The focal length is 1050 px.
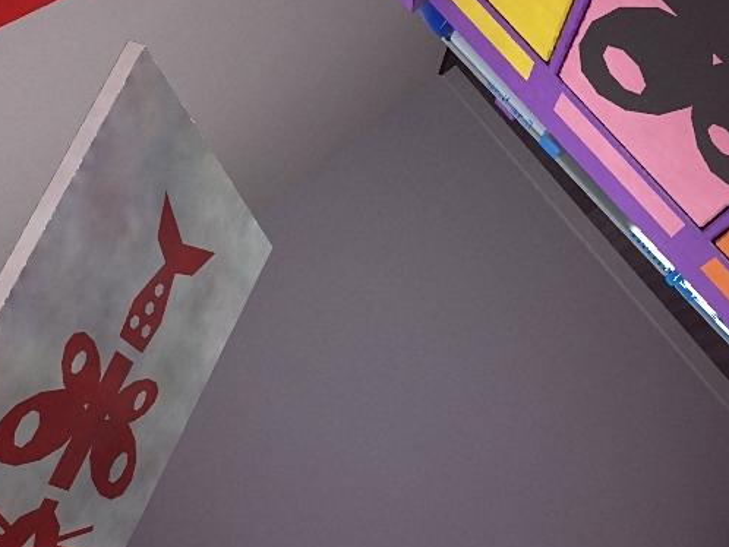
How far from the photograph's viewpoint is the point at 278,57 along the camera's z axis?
65.50 inches

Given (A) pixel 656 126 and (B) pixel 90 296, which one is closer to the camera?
(A) pixel 656 126

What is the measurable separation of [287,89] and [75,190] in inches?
65.44

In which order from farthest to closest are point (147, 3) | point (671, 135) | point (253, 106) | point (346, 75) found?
point (346, 75)
point (253, 106)
point (147, 3)
point (671, 135)

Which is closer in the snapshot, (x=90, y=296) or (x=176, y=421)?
(x=90, y=296)

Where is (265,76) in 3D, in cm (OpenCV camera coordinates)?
(-15.9, -31.7, 169.6)

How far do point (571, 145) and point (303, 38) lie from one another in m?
1.527

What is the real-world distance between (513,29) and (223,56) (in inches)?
53.51

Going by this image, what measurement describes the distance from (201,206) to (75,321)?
0.051 metres

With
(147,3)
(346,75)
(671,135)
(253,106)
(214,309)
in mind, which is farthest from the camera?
(346,75)

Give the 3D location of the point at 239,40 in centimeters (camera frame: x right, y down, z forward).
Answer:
(-17.6, -32.9, 148.5)

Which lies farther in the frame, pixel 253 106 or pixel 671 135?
pixel 253 106

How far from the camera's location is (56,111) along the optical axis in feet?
4.142

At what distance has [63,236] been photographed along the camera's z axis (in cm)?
20.6

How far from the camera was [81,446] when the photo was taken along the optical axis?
0.807ft

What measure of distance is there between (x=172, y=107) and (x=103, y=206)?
0.028 meters

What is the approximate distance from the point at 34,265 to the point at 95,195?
2.1 cm

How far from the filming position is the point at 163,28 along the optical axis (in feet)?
4.195

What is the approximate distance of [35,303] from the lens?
205mm

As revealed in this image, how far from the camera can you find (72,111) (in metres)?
1.295

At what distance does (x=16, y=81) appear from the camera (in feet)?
3.710

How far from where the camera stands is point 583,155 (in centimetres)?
18.9

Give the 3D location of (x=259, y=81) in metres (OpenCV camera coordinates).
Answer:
(-0.168, -0.309, 1.694)
